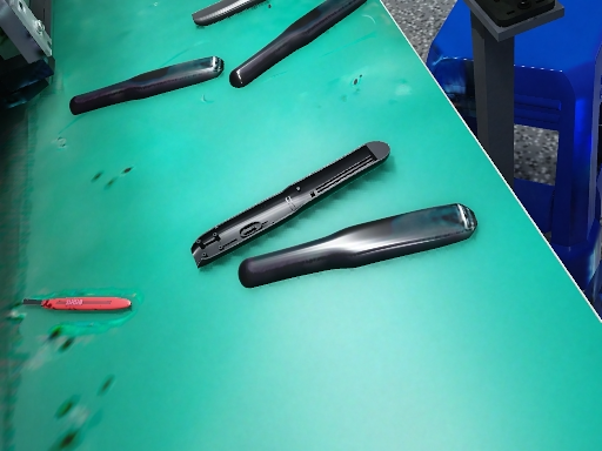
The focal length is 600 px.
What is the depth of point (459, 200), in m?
0.585
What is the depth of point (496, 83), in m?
0.862
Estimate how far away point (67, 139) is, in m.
0.827
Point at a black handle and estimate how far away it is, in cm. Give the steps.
Pixel: (335, 253)
Opposite edges: (237, 274), (475, 217)
Size in pixels = √((475 − 237)² + (274 − 217)²) = 245 px
Physical size ≈ 23.1 cm
Depth = focal length × physical size / size in pixels = 600 × 23.1 / 245 = 56.6 cm
